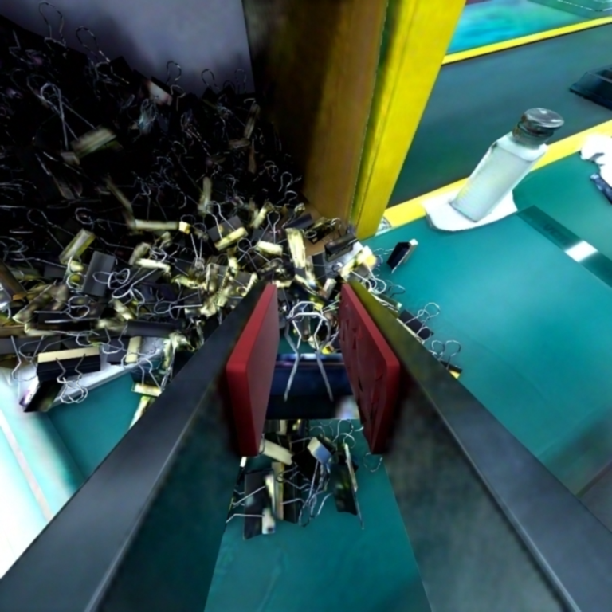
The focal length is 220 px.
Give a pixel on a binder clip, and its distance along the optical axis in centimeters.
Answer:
[264, 520], 17.9 centimeters

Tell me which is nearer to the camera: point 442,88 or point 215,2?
point 215,2

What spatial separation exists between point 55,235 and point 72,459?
0.220 m

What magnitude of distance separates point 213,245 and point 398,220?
0.930 feet

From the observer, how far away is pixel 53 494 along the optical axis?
178 millimetres

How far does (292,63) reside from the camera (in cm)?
23.0

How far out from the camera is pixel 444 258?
322 millimetres

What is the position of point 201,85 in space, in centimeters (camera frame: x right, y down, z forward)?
(-14.3, -30.0, 29.9)

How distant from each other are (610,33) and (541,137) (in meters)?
1.167

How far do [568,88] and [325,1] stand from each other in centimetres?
85.1

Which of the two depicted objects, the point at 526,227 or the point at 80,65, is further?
the point at 526,227

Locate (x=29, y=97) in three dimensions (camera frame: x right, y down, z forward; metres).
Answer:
(-0.269, -0.203, 0.213)

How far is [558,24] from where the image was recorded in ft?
2.547

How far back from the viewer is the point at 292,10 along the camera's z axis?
0.650 feet

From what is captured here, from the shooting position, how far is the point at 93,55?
241mm

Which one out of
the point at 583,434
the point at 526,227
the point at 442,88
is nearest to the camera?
the point at 583,434

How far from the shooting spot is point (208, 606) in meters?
0.172

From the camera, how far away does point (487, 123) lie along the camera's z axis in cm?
49.3
